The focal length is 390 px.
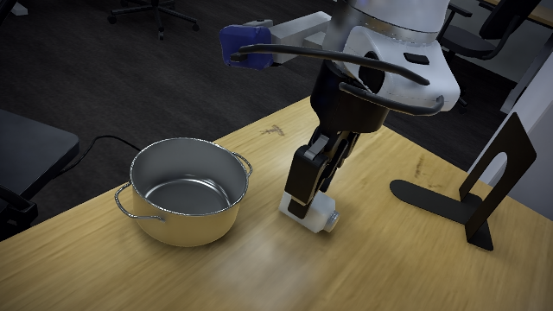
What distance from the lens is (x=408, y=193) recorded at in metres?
0.56

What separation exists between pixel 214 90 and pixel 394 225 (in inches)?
77.32

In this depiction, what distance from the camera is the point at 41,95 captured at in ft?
6.19

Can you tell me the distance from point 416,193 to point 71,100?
184.4 cm

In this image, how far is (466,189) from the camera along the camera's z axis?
22.63 inches

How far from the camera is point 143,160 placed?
0.42 meters

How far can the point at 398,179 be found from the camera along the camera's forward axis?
587mm

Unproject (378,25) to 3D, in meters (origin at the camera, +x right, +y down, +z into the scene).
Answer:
(0.077, -0.097, 0.290)

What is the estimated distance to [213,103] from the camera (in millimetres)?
2216

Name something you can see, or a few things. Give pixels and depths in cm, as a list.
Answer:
- silver metal pot (211, 187): 47.1 cm
- black bookend (416, 195): 56.2 cm

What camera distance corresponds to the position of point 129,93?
208.2 centimetres

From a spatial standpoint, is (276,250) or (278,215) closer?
(276,250)

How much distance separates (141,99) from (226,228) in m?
1.82

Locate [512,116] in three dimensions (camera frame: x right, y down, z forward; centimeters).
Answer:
(31.4, -5.2, 51.6)

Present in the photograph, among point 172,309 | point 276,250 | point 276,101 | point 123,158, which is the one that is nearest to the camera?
point 172,309

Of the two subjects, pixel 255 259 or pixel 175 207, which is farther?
pixel 175 207

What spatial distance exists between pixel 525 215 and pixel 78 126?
1761 millimetres

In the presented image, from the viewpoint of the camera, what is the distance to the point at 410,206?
54.1cm
